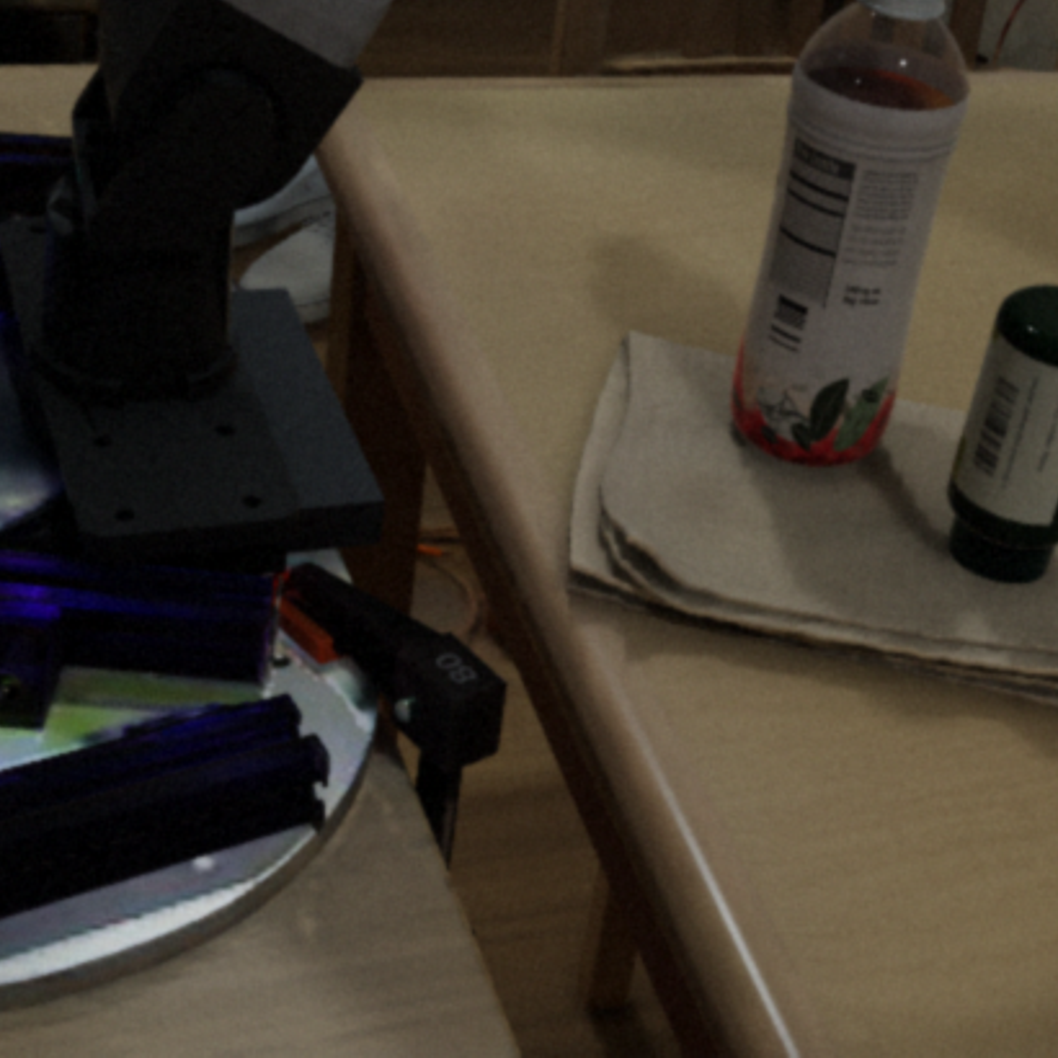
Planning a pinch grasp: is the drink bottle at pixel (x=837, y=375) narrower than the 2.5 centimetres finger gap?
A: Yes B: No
B
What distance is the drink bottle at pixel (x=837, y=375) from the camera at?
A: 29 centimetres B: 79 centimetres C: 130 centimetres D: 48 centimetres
B
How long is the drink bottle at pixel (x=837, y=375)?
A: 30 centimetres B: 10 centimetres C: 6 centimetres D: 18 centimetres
D
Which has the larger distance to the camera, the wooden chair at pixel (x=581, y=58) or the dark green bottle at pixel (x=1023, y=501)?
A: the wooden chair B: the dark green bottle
A
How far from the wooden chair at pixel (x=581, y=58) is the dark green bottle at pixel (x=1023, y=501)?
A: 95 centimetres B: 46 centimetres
A
